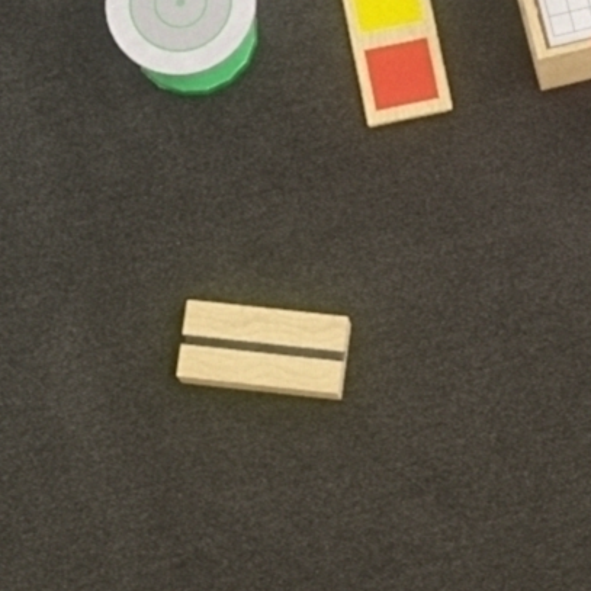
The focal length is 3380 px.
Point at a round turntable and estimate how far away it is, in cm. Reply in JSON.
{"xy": [202, 34], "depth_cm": 270.8}
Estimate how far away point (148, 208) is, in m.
2.768
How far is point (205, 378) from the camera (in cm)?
269.7
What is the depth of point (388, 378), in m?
2.723
